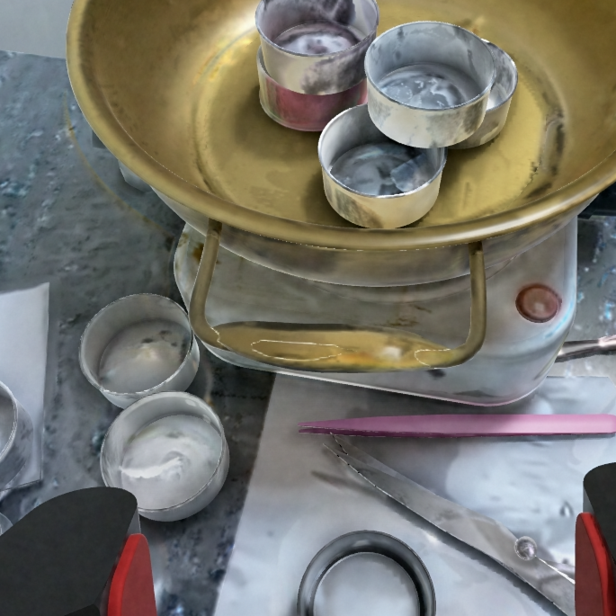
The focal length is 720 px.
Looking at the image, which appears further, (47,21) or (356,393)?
(47,21)

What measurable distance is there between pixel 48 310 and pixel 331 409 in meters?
0.124

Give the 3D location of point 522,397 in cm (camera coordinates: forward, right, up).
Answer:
(26.0, 7.9, -3.2)

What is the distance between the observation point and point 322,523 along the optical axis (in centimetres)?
25.4

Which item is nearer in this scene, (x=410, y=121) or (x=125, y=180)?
(x=410, y=121)

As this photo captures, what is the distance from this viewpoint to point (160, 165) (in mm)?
192

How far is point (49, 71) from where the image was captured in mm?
376

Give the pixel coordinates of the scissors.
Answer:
(397, 485)

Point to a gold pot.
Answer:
[188,19]

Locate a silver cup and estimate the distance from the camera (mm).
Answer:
(451, 73), 241 mm

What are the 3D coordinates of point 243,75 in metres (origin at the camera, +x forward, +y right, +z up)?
(0.278, -0.025, 0.091)

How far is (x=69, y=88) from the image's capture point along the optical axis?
369mm

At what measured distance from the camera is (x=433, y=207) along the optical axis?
239mm

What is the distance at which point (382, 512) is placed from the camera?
25.4 centimetres

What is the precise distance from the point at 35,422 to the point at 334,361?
173 mm

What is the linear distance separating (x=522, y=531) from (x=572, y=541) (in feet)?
0.055

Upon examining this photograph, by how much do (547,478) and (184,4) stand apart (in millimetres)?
225

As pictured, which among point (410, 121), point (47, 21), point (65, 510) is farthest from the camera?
point (47, 21)

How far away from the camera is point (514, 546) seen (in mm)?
240

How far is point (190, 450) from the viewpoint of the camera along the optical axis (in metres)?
0.270

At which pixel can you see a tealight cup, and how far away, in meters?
[156,433], 0.274 meters
